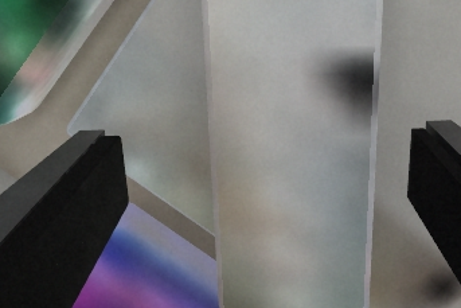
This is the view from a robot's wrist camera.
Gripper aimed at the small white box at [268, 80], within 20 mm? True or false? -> true
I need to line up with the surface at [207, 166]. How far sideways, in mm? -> About 14 mm to the left, I think.
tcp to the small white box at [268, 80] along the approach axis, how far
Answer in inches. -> Around 1 in to go.
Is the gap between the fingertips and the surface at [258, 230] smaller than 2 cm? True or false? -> false
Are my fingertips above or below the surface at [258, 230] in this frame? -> In the frame, the fingertips are above the surface at [258, 230].
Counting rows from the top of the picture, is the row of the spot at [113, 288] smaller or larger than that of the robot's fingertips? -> The row number is larger for the spot at [113, 288].
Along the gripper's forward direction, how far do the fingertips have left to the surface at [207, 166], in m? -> Around 0.04 m to go.
